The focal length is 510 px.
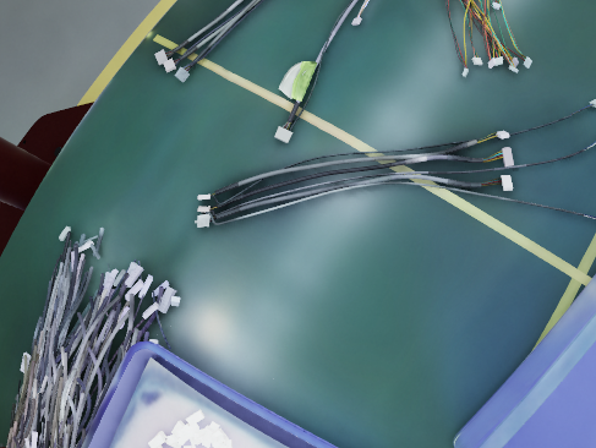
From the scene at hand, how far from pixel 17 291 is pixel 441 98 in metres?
0.633

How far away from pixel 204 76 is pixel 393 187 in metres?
0.301

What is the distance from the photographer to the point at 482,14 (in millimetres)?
579

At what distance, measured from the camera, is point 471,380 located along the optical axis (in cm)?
49.5

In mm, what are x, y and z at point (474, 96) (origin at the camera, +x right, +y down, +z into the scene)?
(205, -156, 570)

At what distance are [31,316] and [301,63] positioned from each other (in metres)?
0.501

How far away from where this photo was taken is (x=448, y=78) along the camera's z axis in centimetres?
58.3

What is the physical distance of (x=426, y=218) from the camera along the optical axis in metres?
0.549

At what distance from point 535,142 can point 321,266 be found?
11.26 inches

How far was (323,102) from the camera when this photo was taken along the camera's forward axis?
614 mm

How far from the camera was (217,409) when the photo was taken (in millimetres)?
527

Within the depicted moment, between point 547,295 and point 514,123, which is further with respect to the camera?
point 514,123

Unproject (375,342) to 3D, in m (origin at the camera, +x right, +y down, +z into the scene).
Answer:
(0.081, 0.126, 0.530)

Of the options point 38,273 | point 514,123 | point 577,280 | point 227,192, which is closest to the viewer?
point 577,280

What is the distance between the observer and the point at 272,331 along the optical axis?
22.09 inches

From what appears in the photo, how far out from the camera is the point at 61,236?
2.096 feet

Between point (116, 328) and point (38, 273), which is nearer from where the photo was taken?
point (116, 328)
